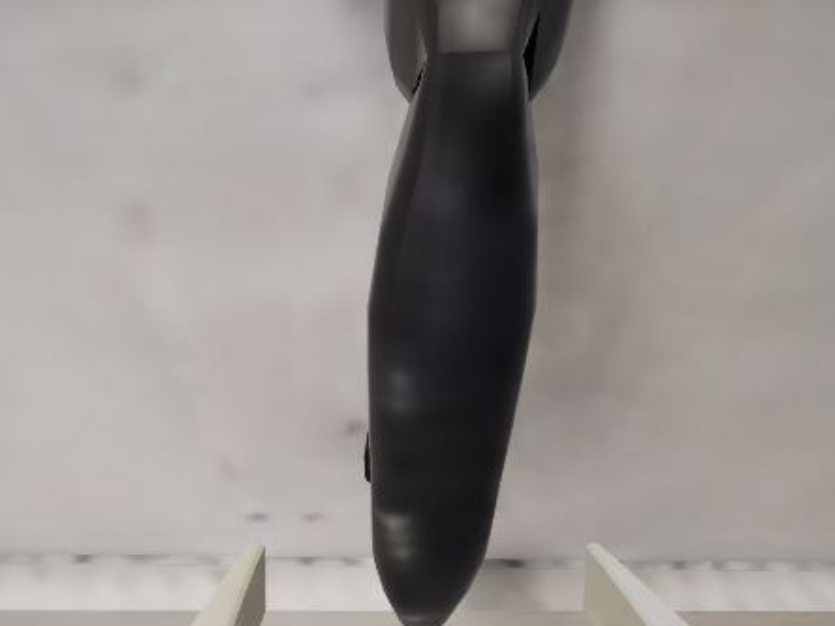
[INFO] left or right from the fingertips to the spot at (x=708, y=277): right
[INFO] lateral correction for the spot at (x=807, y=583): right
[INFO] gripper advance to level with the spot at (x=708, y=277) (centimetres): 1
[INFO] the spot at (x=708, y=277) vertical displacement from TCP boresight, wrist camera (centimetres): 7 up
[INFO] fingertip approach offset of the spot at (x=807, y=583) (centimetres): 14
